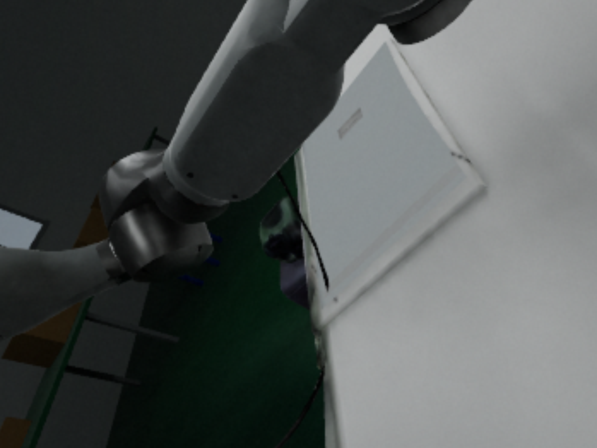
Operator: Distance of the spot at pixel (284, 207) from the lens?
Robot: Around 115.2 cm.
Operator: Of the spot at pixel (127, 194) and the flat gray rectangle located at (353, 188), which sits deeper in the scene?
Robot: That's the flat gray rectangle located at (353, 188).
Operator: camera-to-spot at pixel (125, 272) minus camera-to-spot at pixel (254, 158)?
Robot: The spot at pixel (125, 272) is farther by 14.2 cm.
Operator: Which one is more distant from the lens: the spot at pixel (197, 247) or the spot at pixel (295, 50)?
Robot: The spot at pixel (197, 247) is deeper.
